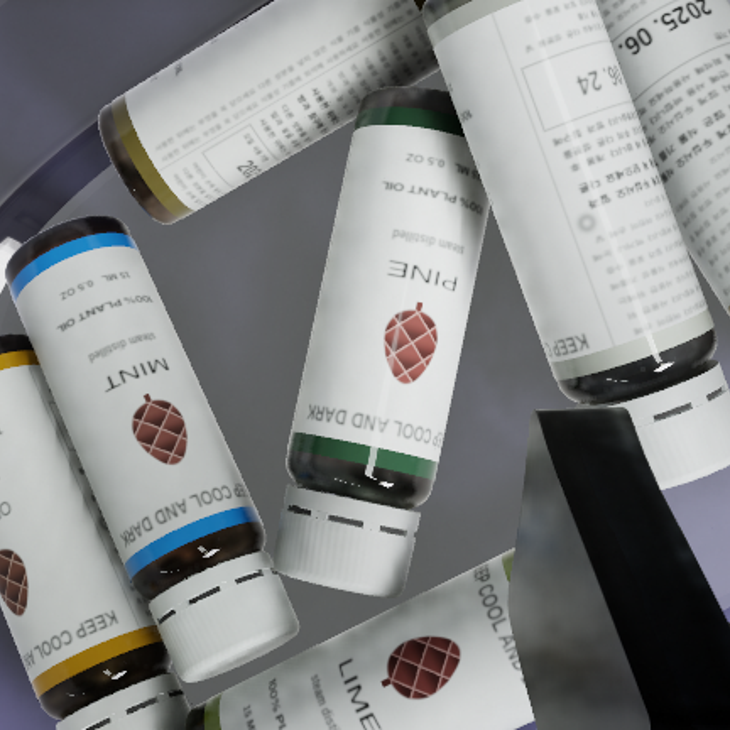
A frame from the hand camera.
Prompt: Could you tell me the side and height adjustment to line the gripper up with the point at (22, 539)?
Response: 0.028 m left, then 0.067 m down.

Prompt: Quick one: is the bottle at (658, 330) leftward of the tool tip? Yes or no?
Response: No.

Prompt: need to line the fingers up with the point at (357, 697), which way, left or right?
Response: Right.

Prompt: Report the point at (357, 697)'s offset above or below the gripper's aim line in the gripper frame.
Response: 0.073 m down.

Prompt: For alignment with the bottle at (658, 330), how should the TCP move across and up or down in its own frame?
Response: 0.064 m right, then 0.021 m down.

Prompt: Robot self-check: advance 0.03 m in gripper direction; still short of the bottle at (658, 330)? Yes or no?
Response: Yes.

